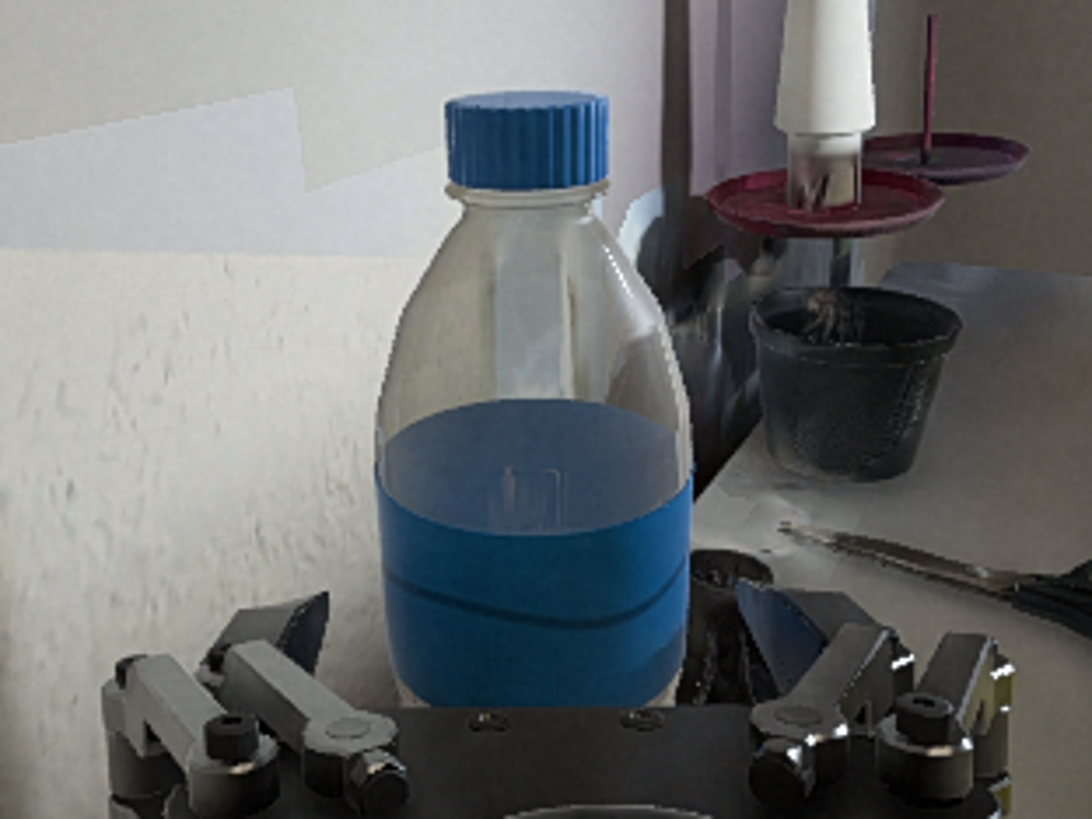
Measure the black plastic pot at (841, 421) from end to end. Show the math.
Real size: about 8.4 cm
Opposite edges: (760, 385), (937, 385)
Apparent size = 937 - 760 = 177 px
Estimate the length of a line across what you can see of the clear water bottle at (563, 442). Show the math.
Real size: about 6.0 cm
Opposite edges: (375, 442), (689, 442)
Apparent size = 689 - 375 = 314 px
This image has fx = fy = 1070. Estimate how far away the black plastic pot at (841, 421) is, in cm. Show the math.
Depth = focal length * real size / apparent size = 1070 * 8.4 / 177 = 50.8 cm
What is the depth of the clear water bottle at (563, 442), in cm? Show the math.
Depth = focal length * real size / apparent size = 1070 * 6.0 / 314 = 20.4 cm
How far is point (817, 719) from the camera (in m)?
0.122
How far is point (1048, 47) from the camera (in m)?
1.783
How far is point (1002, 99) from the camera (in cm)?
184.3
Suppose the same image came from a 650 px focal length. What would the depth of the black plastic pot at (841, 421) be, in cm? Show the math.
Depth = focal length * real size / apparent size = 650 * 8.4 / 177 = 30.8 cm
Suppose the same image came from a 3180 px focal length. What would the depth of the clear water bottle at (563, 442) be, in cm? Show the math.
Depth = focal length * real size / apparent size = 3180 * 6.0 / 314 = 60.8 cm
